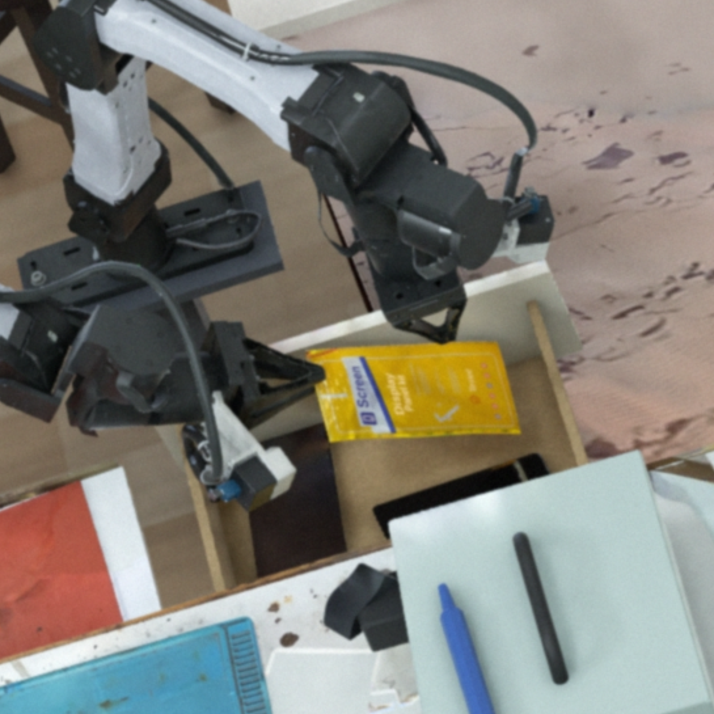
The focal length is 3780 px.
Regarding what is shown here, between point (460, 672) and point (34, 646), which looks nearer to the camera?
point (460, 672)

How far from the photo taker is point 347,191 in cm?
278.5

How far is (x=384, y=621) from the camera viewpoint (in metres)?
2.828

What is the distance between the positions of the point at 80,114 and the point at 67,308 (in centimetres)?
15.7

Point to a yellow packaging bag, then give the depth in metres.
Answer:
[442, 402], 3.120 metres

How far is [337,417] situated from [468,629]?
1.235 ft

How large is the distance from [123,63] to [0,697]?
509mm

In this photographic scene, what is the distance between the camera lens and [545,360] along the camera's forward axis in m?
3.118

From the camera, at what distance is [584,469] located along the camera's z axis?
9.250 ft

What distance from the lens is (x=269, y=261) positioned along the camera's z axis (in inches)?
126.86

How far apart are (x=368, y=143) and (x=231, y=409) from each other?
1.220ft

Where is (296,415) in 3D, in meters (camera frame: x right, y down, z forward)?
(-0.051, 0.050, 3.217)

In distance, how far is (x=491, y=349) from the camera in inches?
124.75

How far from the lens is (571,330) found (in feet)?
10.507

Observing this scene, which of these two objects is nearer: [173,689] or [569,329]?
[173,689]

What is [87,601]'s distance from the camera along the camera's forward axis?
10.105 ft

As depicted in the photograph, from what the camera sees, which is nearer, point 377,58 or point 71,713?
point 377,58

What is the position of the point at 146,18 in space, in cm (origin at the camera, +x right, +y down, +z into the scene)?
(-15.7, -25.2, 281.7)
